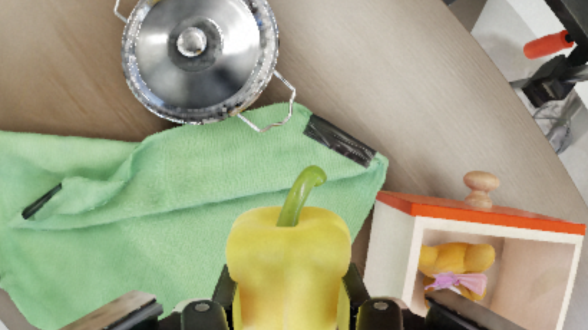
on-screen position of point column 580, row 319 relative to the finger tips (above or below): Below.
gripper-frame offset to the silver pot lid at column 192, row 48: 5.5 centimeters left, then 10.6 centimeters up, then 9.1 centimeters forward.
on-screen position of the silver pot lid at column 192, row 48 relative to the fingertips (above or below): Above.
